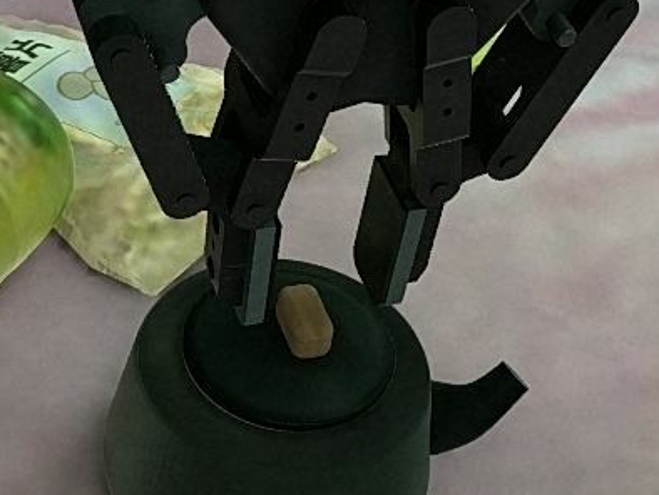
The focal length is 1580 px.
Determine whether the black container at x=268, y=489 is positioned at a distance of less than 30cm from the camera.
no

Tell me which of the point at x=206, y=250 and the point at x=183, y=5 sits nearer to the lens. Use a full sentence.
Between the point at x=206, y=250 and the point at x=183, y=5, the one closer to the camera is the point at x=183, y=5.

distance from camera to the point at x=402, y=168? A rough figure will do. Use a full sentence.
From the lens, the point at x=402, y=168 is about 40cm away.

